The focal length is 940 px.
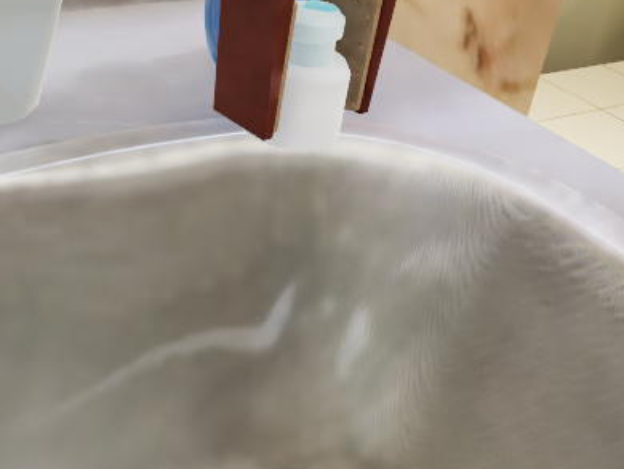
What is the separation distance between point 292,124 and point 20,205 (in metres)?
0.15

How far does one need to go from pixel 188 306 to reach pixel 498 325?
0.471 ft

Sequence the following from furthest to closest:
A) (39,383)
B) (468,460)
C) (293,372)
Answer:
(293,372) > (468,460) > (39,383)

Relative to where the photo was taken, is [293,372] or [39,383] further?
[293,372]

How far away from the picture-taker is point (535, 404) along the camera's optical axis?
1.391 ft

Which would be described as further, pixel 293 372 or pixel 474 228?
pixel 293 372

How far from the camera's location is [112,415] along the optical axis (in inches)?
17.93

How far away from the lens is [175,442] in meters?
0.49

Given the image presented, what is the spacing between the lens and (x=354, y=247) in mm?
466

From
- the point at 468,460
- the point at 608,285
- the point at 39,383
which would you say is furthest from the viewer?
the point at 468,460

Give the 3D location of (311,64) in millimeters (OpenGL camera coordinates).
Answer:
(0, 49, -272)

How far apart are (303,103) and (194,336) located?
0.22m

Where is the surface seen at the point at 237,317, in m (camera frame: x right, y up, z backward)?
(-0.037, -0.042, -0.471)

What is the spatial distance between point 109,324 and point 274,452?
5.77 inches

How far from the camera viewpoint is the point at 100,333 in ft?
1.40

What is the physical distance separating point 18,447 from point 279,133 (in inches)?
9.39

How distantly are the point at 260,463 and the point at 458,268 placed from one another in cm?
16.7

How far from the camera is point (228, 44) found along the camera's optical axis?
0.27 metres

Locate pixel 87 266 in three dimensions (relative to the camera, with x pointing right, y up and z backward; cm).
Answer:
(-9.9, -1.4, -40.7)

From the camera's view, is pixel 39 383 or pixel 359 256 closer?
pixel 39 383

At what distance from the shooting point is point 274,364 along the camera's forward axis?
500mm

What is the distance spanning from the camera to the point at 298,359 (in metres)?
0.50

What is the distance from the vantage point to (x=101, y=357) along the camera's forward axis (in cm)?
43.5
